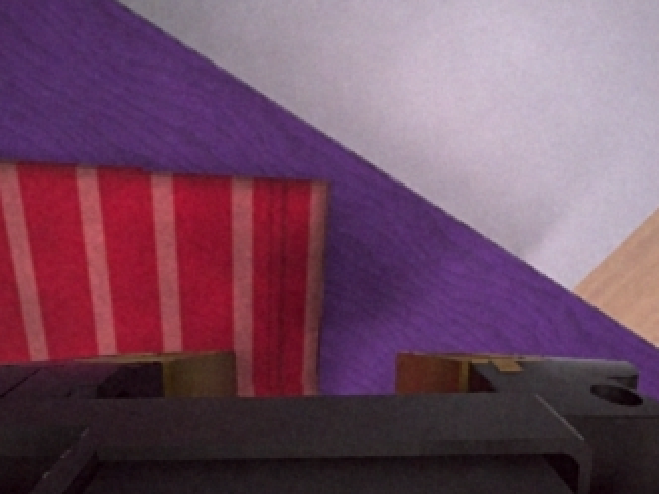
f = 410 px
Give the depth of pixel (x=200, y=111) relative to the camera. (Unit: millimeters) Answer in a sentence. Pixel (x=200, y=111) lies at roughly 130 millimeters from the camera.
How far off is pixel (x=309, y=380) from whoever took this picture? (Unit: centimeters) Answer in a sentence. Along the camera's viewing axis, pixel (x=309, y=380) is 15.7 centimeters out.
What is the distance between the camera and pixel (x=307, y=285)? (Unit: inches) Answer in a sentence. Pixel (x=307, y=285) has a depth from the camera of 5.7 inches.
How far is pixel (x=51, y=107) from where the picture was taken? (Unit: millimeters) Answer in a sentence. The camera is separated from pixel (x=51, y=107) by 129 millimeters.
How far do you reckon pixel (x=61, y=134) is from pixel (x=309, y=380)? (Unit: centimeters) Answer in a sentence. Pixel (x=61, y=134) and pixel (x=309, y=380) are 12.1 centimeters apart.
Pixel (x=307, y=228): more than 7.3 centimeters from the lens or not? Yes
